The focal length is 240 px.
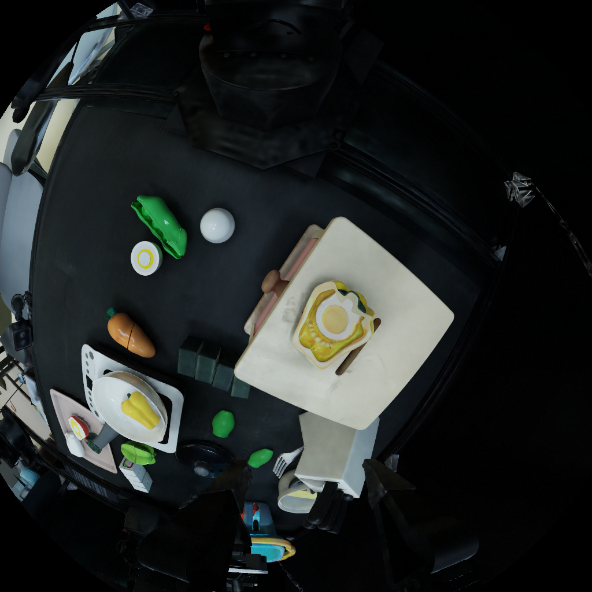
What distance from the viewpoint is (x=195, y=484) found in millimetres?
363

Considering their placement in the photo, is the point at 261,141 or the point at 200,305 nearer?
the point at 261,141

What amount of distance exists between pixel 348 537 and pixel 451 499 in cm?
28.7

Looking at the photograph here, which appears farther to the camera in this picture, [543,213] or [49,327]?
[49,327]

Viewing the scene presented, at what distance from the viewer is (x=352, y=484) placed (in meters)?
0.21

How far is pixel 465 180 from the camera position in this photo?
27.0 cm

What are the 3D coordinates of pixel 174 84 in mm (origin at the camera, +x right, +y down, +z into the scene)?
(-161, -279, 195)

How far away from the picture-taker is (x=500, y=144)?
8.82 inches

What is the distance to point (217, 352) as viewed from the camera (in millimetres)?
268

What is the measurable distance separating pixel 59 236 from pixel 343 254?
39.6cm

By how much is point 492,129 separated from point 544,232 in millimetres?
181

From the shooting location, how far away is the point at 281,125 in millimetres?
196

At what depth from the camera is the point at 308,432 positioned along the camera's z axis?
11.32 inches

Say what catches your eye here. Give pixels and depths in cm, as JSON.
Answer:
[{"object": "dark green block", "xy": [206, 373], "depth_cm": 25.5}, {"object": "white pan", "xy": [111, 399], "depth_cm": 24.9}, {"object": "white egg", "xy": [213, 222], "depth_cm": 22.8}]

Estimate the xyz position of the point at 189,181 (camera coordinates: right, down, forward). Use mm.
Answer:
(-124, -133, 236)

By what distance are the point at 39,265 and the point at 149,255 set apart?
0.865 feet

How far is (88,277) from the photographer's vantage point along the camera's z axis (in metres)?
0.24

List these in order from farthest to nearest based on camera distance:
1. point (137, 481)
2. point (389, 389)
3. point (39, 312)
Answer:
point (137, 481)
point (39, 312)
point (389, 389)
